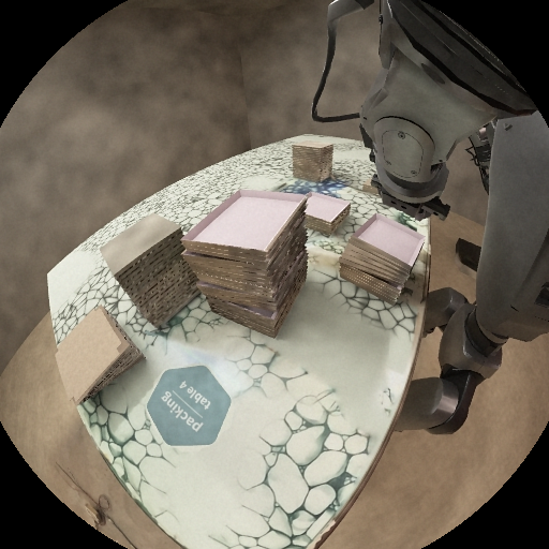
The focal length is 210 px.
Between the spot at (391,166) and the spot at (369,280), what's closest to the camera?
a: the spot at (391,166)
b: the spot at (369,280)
a: the spot at (391,166)
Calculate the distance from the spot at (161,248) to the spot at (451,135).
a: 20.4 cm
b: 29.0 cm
b: 29.0 cm
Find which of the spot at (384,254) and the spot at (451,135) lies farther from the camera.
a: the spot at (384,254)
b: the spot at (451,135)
a: the spot at (384,254)
